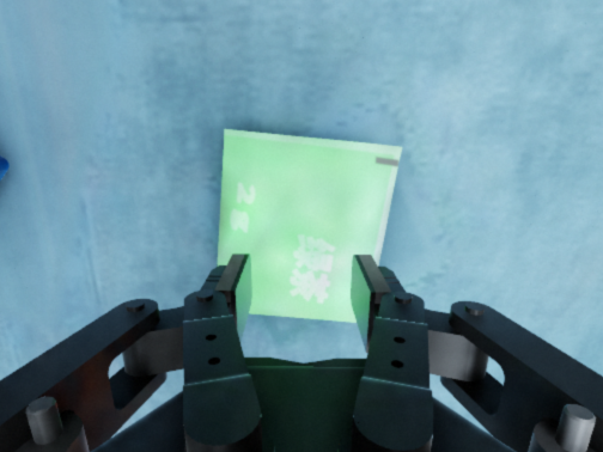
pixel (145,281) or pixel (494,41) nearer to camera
pixel (494,41)
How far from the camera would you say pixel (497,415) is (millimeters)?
95 millimeters
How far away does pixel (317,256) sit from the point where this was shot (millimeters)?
208 millimeters
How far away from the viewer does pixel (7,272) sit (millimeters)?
214 millimeters
